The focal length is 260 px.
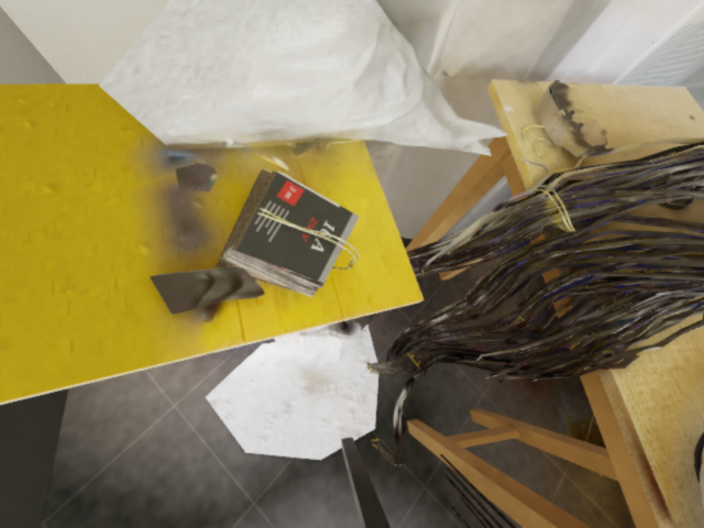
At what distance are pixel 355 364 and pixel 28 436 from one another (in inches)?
44.85

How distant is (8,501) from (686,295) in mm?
1707

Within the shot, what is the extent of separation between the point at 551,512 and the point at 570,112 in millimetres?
644

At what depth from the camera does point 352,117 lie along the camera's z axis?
421 millimetres

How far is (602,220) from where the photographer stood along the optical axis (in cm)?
31.7

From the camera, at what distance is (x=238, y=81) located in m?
0.366

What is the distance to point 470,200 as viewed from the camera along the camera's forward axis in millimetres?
596

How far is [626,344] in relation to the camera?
0.280 metres

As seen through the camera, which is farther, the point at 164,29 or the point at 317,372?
the point at 317,372

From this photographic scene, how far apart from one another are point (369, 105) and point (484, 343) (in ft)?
1.342

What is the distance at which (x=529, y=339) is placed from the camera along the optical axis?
1.086 feet

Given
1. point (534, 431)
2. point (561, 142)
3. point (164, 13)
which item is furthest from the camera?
point (534, 431)

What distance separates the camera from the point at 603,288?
0.294m

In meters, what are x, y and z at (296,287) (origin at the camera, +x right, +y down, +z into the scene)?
(-0.062, 0.028, 0.287)

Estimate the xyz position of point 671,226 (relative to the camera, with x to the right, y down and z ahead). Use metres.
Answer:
(0.376, -0.043, 0.307)

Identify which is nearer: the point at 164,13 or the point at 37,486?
the point at 164,13

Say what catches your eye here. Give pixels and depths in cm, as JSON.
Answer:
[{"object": "dark wavy strip", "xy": [188, 287], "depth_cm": 31.2}, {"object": "white sack", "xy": [198, 61], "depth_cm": 33.9}, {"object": "ragged dark curled strip", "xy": [567, 127], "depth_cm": 36.9}]

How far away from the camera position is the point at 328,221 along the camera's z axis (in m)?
0.285
